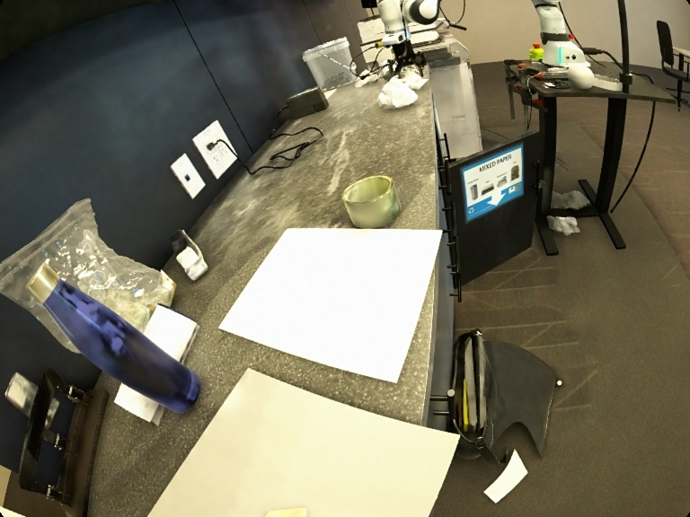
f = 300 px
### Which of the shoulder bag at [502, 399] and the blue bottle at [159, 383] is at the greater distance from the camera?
The shoulder bag.

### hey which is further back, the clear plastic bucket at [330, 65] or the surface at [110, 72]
The clear plastic bucket at [330, 65].

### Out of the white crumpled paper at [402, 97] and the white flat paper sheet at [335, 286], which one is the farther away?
The white crumpled paper.

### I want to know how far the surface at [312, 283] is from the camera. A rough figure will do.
~42 centimeters.

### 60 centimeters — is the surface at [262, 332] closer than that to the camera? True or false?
True.

